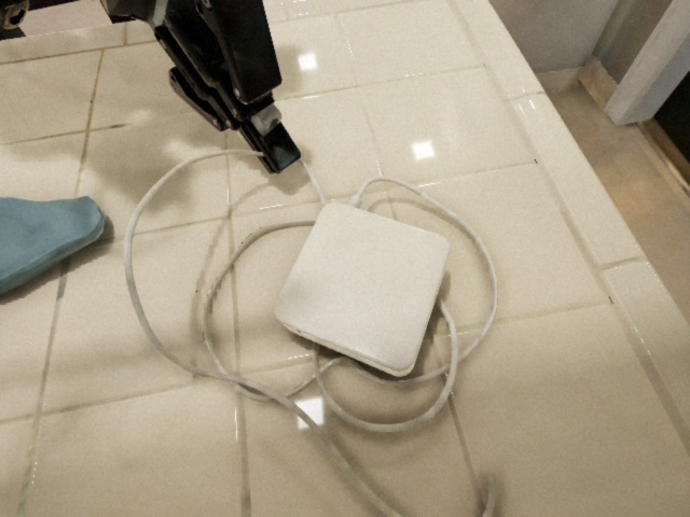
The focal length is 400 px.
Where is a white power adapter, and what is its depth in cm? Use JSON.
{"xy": [363, 256], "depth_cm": 22.3}
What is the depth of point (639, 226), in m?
1.316
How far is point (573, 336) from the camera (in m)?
0.229
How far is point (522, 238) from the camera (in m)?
0.261
